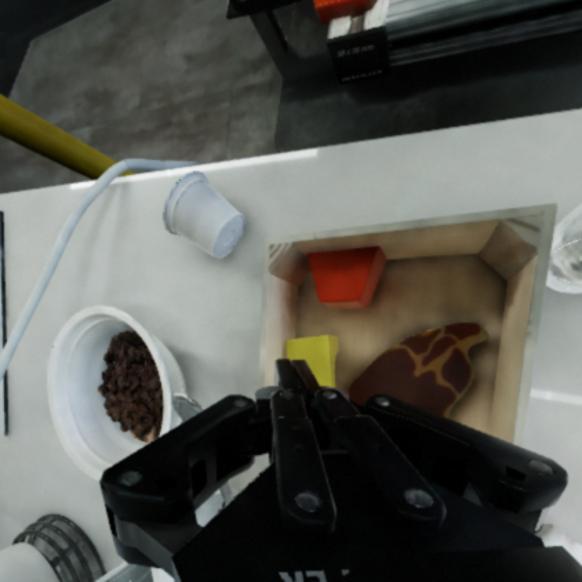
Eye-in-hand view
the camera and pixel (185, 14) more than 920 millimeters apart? yes
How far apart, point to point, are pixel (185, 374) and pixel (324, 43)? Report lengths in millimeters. roughly 292 millimeters
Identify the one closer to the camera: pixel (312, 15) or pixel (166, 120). pixel (312, 15)
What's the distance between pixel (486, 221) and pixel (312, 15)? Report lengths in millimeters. roughly 258 millimeters
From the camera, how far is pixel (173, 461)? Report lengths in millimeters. roughly 75 millimeters
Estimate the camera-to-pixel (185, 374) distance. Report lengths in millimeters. roughly 285 millimeters
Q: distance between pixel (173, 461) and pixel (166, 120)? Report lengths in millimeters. roughly 1664 millimeters
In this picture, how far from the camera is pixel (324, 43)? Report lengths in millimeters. roughly 334 millimeters
